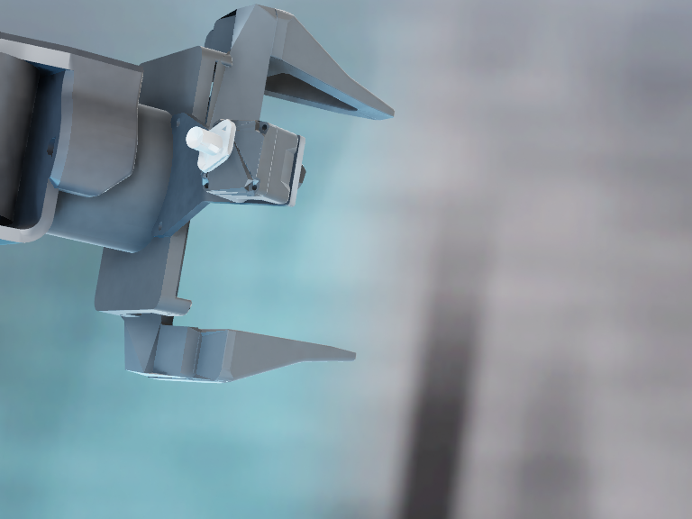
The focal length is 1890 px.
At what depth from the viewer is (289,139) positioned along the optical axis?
65.1 centimetres

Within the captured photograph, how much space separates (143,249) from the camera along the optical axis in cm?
72.2

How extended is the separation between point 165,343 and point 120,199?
7.0cm

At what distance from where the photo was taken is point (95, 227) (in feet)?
2.315

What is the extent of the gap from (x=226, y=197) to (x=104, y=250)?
114 millimetres

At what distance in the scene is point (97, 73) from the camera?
2.276 feet

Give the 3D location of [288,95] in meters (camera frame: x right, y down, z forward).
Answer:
(-0.024, -0.068, 0.780)

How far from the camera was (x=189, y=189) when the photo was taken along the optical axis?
688mm

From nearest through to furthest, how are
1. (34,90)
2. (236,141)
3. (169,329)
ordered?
(236,141) < (34,90) < (169,329)

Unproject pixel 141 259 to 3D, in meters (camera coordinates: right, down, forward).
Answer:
(-0.079, 0.000, 0.722)

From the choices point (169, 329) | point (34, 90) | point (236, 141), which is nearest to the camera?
point (236, 141)

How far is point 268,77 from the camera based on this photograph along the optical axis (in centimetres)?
77.9

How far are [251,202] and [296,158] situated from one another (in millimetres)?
23

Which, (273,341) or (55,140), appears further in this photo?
(273,341)

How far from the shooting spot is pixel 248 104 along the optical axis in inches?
28.34

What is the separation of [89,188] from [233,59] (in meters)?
0.079

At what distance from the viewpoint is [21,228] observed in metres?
0.692

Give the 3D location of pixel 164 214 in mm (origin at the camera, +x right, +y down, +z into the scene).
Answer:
(-68, -17, 703)

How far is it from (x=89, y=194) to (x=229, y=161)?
0.069 meters

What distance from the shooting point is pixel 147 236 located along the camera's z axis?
0.715m

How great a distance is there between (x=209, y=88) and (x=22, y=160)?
7.5 centimetres

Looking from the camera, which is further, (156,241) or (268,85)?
(268,85)
